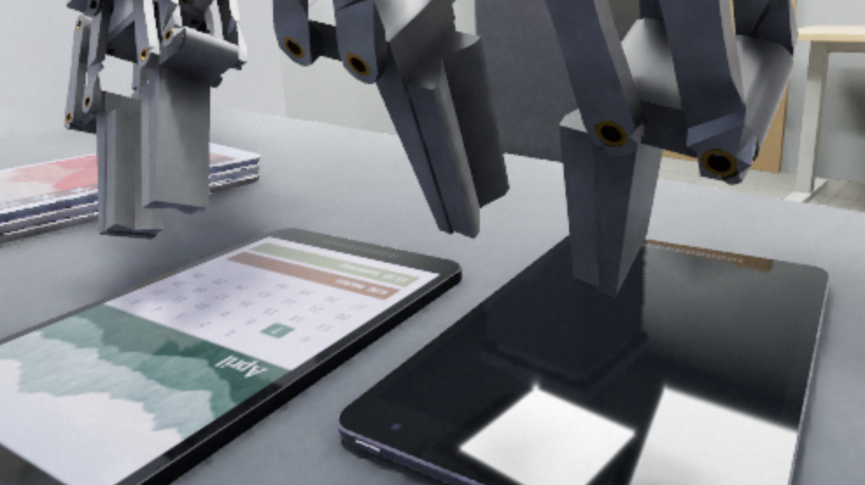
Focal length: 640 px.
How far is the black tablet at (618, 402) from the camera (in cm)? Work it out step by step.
Real size ≈ 13.3 cm
Edges: (404, 362), (800, 437)
Apparent size = √((800 - 404)² + (437 - 362)²) = 403 px
Distance = focal length × real size / apparent size = 640 × 13.3 / 403 = 21.1 cm
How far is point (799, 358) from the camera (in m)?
0.232
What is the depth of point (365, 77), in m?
0.142
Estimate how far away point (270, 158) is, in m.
0.590
